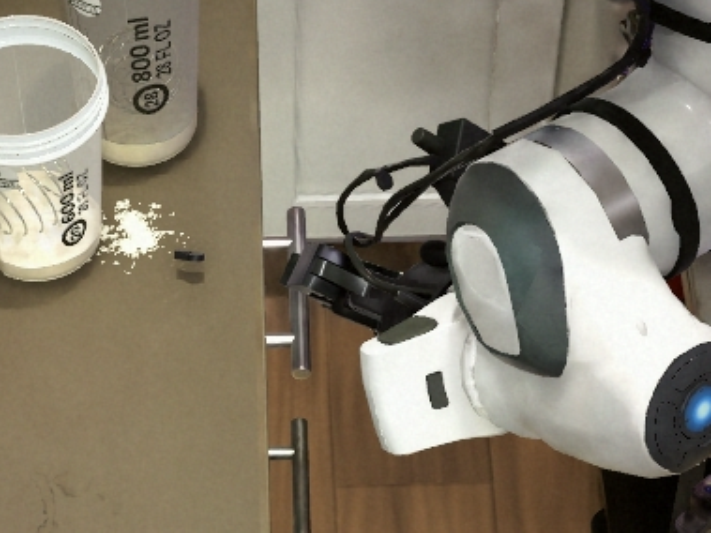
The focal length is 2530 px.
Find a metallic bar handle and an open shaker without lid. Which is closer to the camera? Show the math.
Metallic bar handle: at (291, 340), depth ~ 153.5 cm
Open shaker without lid: at (38, 151), depth ~ 131.4 cm
Comparison: 131.4 < 153.5
Closer: open shaker without lid
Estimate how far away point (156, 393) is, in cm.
136.7
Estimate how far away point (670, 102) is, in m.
1.265
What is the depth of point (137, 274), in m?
1.418
